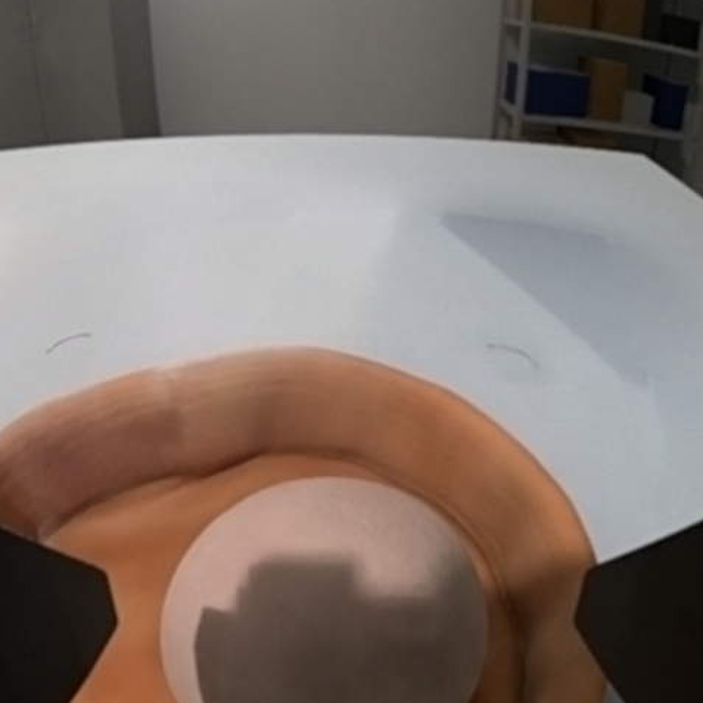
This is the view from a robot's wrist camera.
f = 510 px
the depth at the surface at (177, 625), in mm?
Measured from the camera, the surface at (177, 625) is 100 mm away.
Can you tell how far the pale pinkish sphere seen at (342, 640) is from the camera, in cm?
From the viewpoint of this photo, the pale pinkish sphere seen at (342, 640) is 8.9 cm away.
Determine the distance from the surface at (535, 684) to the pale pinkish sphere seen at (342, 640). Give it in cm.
In the real scene, the surface at (535, 684) and the pale pinkish sphere seen at (342, 640) are separated by 9.4 cm, point to point.
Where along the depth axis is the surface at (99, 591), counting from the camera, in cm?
In camera coordinates, the surface at (99, 591) has a depth of 6.6 cm.
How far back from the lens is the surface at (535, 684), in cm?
The depth of the surface at (535, 684) is 13.6 cm.
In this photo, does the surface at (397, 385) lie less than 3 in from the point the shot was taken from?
No
